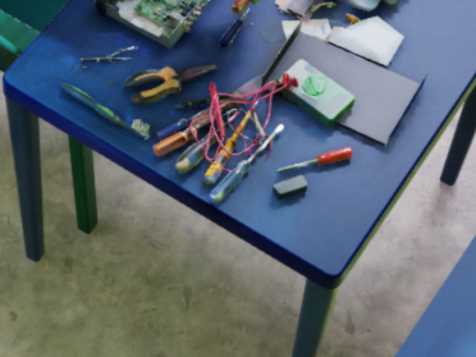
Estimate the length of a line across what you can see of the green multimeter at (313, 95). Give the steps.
True size ≈ 7.6 cm
Opposite edges: (304, 109), (328, 76)
Size in the image = √((328 − 304)² + (109 − 76)²) = 41 px
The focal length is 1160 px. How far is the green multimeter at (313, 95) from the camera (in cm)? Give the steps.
Distance from the camera = focal length × true size ÷ size in the image = 1160 × 7.6 ÷ 41 = 215.0 cm
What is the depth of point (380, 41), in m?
2.129
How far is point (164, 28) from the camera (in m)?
2.189
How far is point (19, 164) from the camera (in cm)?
239.2
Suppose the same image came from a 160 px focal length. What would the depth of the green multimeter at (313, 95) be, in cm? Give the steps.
Distance from the camera = focal length × true size ÷ size in the image = 160 × 7.6 ÷ 41 = 29.7 cm
